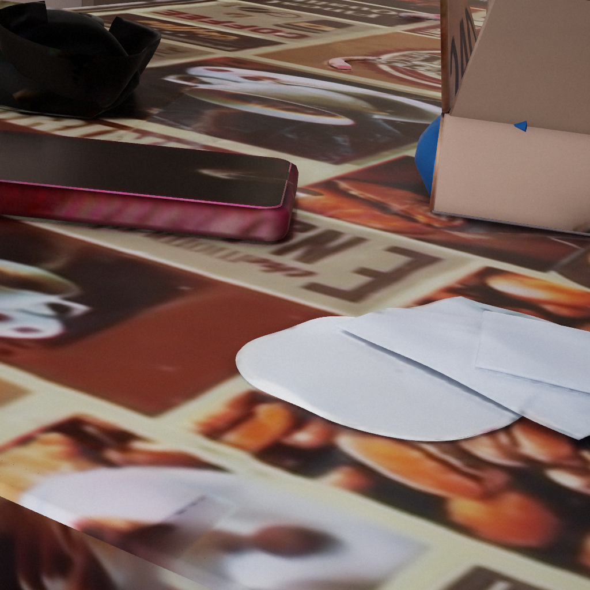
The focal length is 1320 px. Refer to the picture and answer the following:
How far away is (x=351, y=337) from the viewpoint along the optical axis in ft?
1.162

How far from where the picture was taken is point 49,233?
0.425m

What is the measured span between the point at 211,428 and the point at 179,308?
7.8 centimetres

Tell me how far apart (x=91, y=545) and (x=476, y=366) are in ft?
0.395

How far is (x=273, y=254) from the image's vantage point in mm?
426

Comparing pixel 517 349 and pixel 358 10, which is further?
pixel 358 10

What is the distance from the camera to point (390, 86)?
0.735m

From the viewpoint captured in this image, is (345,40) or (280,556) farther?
(345,40)

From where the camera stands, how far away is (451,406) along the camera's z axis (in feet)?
1.053

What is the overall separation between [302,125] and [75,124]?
107mm

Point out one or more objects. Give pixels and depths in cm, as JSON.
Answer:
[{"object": "dark phone", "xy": [200, 204], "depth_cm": 43.2}, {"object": "black accessory", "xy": [48, 39], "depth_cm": 59.5}, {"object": "small white rectangle", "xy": [538, 346], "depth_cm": 35.0}]

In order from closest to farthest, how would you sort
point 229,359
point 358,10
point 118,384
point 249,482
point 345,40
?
point 249,482 < point 118,384 < point 229,359 < point 345,40 < point 358,10

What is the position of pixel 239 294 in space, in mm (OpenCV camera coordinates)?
(-16, 0, 387)

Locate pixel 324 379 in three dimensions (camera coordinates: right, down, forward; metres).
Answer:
(0.007, 0.021, 0.330)

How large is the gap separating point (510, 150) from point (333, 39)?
1.407 feet

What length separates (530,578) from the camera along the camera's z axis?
9.88 inches

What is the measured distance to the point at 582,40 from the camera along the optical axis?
16.95 inches

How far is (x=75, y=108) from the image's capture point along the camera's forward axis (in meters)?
0.586
